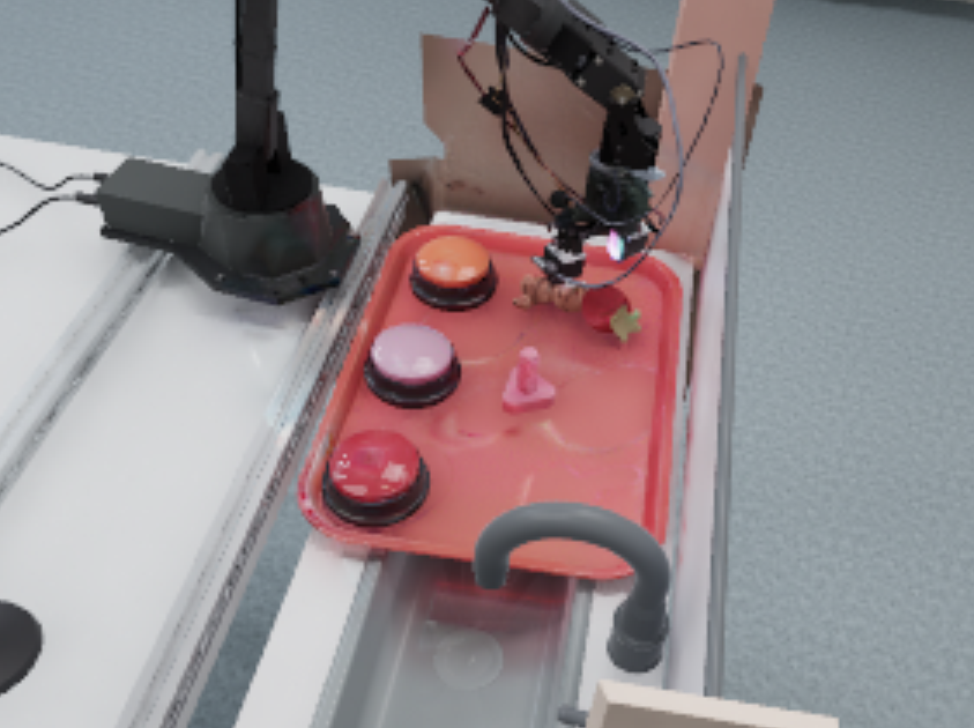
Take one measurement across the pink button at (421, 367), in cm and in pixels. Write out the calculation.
True size ≈ 8.4 cm
Edges: (363, 367), (460, 367)
Size in the image = 460 − 363 = 97 px
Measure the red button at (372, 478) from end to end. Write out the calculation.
True size ≈ 8.4 cm
Edges: (322, 478), (429, 478)
Size in the image = 429 − 322 = 107 px
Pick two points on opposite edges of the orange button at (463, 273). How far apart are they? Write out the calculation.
True size ≈ 8.7 cm
Edges: (409, 273), (499, 273)
Size in the image = 499 − 409 = 90 px
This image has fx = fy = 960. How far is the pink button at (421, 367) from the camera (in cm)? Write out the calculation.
Depth = focal length × true size ÷ size in the image = 960 × 8.4 ÷ 97 = 83.1 cm
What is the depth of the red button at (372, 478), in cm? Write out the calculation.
Depth = focal length × true size ÷ size in the image = 960 × 8.4 ÷ 107 = 75.4 cm
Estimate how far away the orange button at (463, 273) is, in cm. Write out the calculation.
Depth = focal length × true size ÷ size in the image = 960 × 8.7 ÷ 90 = 92.8 cm
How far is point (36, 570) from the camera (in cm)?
71.8
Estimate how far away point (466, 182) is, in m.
1.033
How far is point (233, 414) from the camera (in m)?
0.833
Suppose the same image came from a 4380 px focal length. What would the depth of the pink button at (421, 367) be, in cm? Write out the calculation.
Depth = focal length × true size ÷ size in the image = 4380 × 8.4 ÷ 97 = 379.3 cm
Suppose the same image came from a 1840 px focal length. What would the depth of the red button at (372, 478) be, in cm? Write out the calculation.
Depth = focal length × true size ÷ size in the image = 1840 × 8.4 ÷ 107 = 144.4 cm
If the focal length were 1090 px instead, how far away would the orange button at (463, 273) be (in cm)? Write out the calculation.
Depth = focal length × true size ÷ size in the image = 1090 × 8.7 ÷ 90 = 105.4 cm
